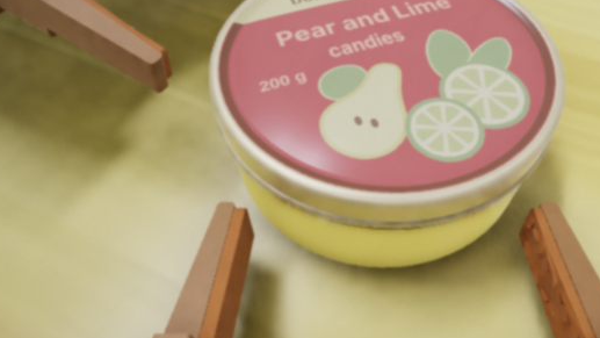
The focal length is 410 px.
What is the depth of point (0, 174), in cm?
13.6
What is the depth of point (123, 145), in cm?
14.3
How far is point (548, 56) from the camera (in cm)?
11.4
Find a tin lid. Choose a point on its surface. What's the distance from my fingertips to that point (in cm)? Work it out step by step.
Where the fingertips would meet: at (386, 221), depth ~ 10.9 cm
Tin lid: at (359, 112), depth ~ 10.2 cm
Ahead = object depth - fingertip depth = 10.2 - 10.9 = -0.7 cm
Right of the fingertips ~ -0.7 cm
Down from the fingertips ~ -2.8 cm
Total distance = sqrt(ahead**2 + right**2 + down**2) = sqrt((-0.7)**2 + (-0.7)**2 + (-2.8)**2) = 3.0 cm
